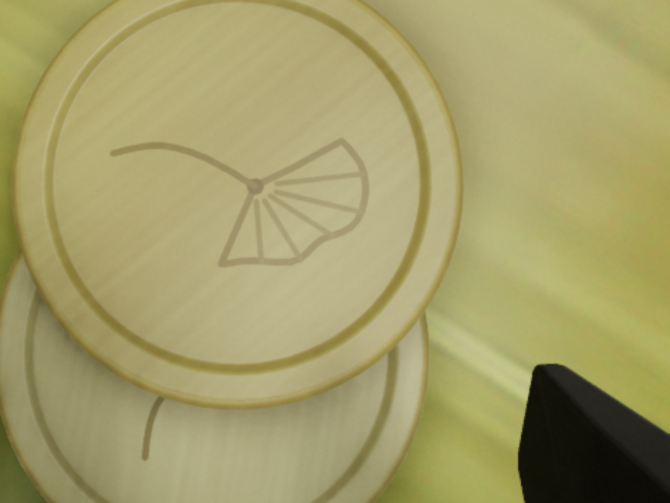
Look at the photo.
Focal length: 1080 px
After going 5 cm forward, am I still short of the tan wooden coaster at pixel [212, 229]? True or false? True.
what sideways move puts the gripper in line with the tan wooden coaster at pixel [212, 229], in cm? Left 0.2 cm.
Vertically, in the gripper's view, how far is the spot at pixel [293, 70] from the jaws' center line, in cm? Up 0.2 cm.
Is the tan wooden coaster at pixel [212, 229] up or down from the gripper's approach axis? Down.
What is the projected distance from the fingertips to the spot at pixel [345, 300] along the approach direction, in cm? About 5.9 cm.
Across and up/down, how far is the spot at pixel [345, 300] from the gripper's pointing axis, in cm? Right 2.0 cm and down 2.8 cm.
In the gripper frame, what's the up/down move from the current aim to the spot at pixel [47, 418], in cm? Down 5.2 cm.
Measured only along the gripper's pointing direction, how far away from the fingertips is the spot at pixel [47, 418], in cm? About 5.7 cm.
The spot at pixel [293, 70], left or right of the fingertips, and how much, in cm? Right 1.2 cm.
